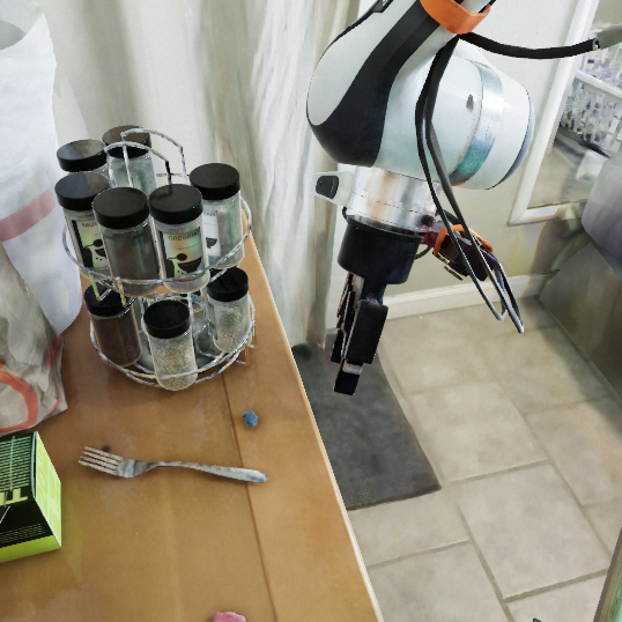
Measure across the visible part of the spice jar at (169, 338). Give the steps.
Actual size ≈ 7.7 cm
Edge pixels: (164, 299), (174, 374)
Size in the image = √((174 - 164)² + (374 - 299)²) = 76 px
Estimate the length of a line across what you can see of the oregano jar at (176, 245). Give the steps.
Actual size ≈ 4.2 cm
Edge pixels: (157, 248), (205, 242)
Size in the image = √((205 - 157)² + (248 - 242)²) = 48 px
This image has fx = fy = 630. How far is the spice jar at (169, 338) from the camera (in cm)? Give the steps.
Depth = focal length × actual size / size in the image = 630 × 7.7 / 76 = 63.8 cm
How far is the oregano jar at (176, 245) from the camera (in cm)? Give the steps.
Depth = focal length × actual size / size in the image = 630 × 4.2 / 48 = 55.1 cm
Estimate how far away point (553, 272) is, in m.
2.17
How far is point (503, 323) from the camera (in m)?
2.10
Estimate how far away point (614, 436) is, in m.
1.78
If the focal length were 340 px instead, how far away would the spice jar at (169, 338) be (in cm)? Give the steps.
Depth = focal length × actual size / size in the image = 340 × 7.7 / 76 = 34.4 cm
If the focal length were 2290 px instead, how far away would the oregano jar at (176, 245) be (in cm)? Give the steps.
Depth = focal length × actual size / size in the image = 2290 × 4.2 / 48 = 200.4 cm
